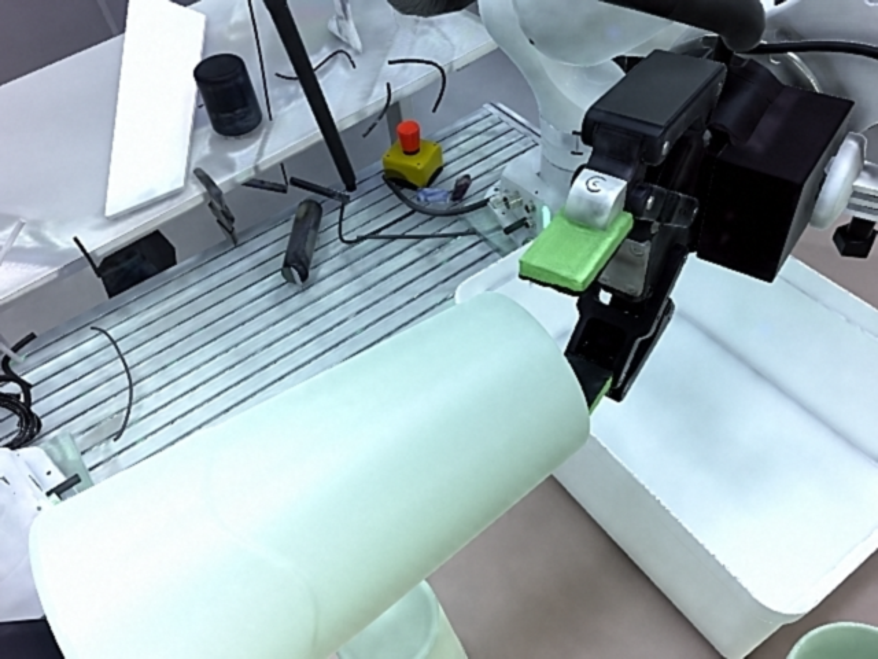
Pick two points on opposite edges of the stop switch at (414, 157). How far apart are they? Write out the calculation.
Real size ≈ 9.0 cm
Edges: (391, 146), (441, 171)
Apparent size = √((441 - 391)² + (171 - 146)²) = 56 px
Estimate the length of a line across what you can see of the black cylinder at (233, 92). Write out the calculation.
Real size ≈ 7.8 cm
Edges: (203, 103), (252, 86)
Apparent size = √((252 - 203)² + (103 - 86)²) = 52 px
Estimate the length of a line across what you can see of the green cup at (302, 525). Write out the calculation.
Real size ≈ 16.0 cm
Edges: (59, 646), (581, 388)
Apparent size = √((581 - 59)² + (646 - 388)²) = 582 px
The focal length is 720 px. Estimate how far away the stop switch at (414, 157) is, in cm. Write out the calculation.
Depth = focal length · real size / apparent size = 720 · 9.0 / 56 = 115.7 cm
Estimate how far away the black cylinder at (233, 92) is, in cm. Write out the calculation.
Depth = focal length · real size / apparent size = 720 · 7.8 / 52 = 108.0 cm
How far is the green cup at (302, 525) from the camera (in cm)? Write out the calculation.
Depth = focal length · real size / apparent size = 720 · 16.0 / 582 = 19.8 cm
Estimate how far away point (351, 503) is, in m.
0.20
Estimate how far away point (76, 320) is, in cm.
104.3
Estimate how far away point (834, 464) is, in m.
0.63
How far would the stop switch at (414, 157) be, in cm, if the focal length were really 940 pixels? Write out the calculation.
Depth = focal length · real size / apparent size = 940 · 9.0 / 56 = 151.1 cm
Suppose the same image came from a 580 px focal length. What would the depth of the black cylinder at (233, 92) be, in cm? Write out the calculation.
Depth = focal length · real size / apparent size = 580 · 7.8 / 52 = 87.0 cm
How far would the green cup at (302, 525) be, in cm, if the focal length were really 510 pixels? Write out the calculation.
Depth = focal length · real size / apparent size = 510 · 16.0 / 582 = 14.0 cm
